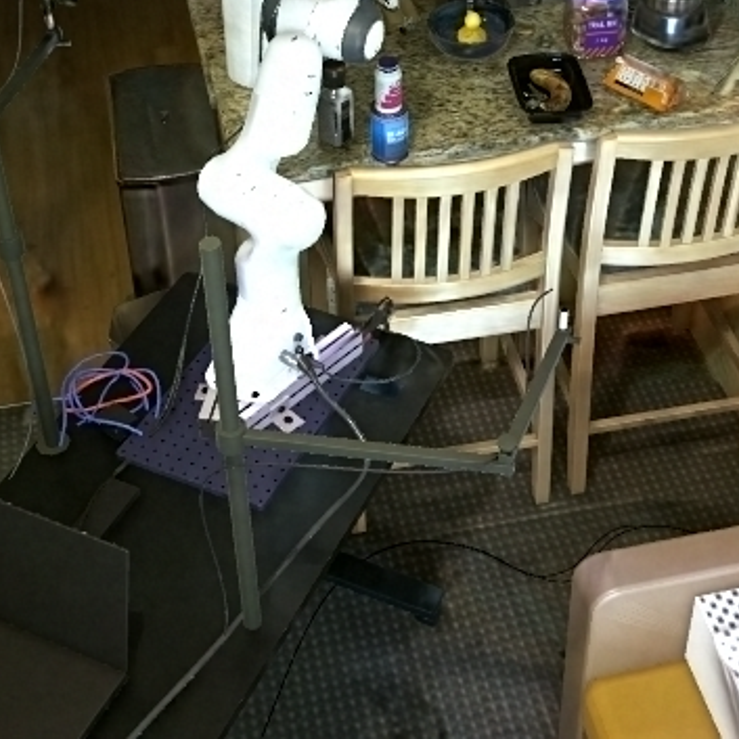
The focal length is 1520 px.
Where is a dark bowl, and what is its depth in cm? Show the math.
Location: (446, 36)
Edge pixels: (429, 29), (512, 29)
Size in the image = 512 - 429 = 83 px
Physical size ≈ 18.3 cm
Distance from the camera = focal length * physical size / size in the image = 1520 * 18.3 / 83 = 335.1 cm
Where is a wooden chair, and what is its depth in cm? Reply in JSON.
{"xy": [698, 235], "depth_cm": 335.1}
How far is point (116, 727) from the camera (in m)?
2.270
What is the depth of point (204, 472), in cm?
265.6
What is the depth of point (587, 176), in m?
3.528
